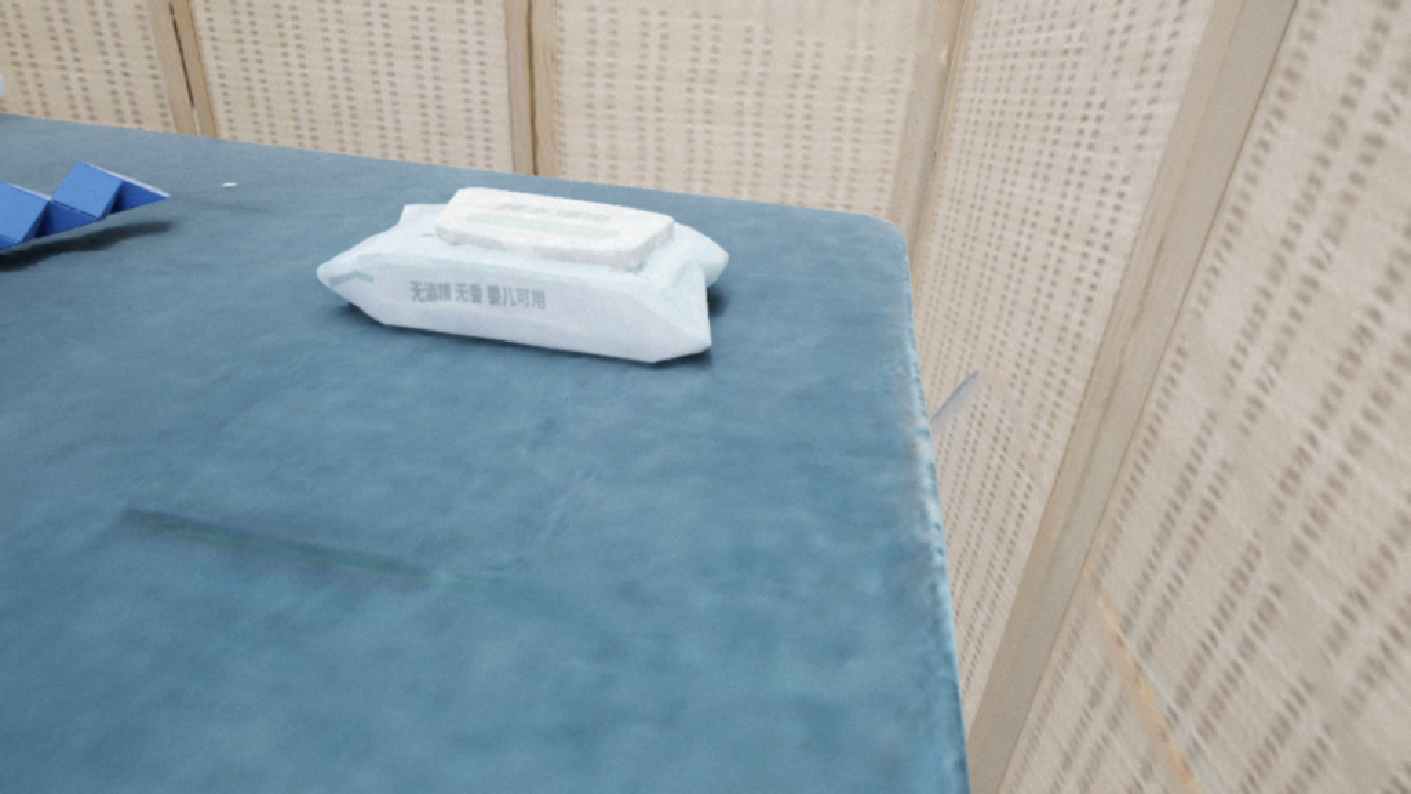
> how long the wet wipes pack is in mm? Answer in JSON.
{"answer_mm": 180}
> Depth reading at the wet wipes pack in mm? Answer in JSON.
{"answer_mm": 395}
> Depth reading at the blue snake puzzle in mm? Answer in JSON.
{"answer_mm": 442}
